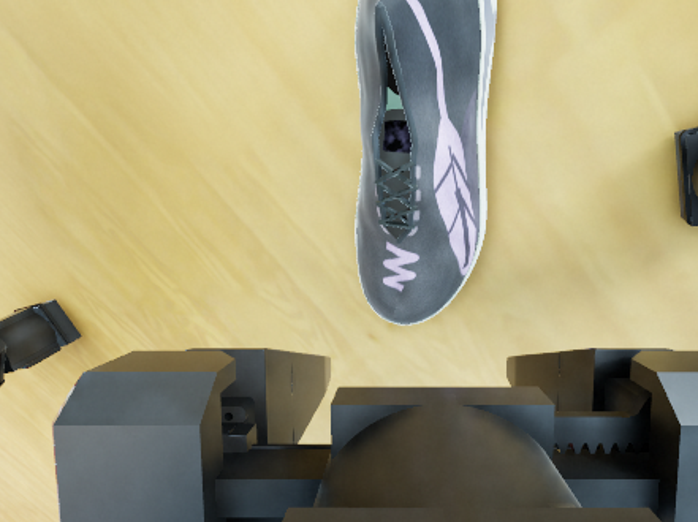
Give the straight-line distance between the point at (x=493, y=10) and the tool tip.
22.2 cm
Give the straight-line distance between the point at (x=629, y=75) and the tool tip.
23.3 cm
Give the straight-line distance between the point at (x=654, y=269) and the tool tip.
22.4 cm
